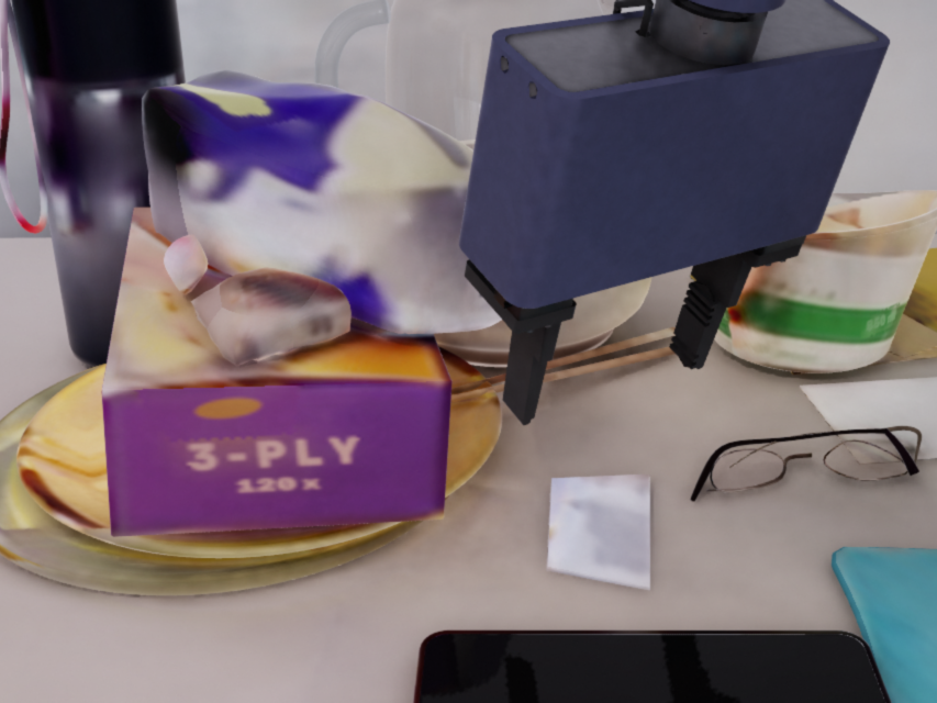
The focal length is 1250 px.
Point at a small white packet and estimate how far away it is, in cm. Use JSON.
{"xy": [598, 524], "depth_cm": 56.2}
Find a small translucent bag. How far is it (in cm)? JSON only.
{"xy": [233, 319], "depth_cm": 50.6}
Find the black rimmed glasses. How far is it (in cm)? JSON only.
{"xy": [726, 467], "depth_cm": 60.4}
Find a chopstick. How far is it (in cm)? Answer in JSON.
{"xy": [623, 360], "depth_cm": 70.8}
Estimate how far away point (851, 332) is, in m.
0.689
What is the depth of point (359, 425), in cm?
50.0
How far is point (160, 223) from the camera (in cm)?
61.9
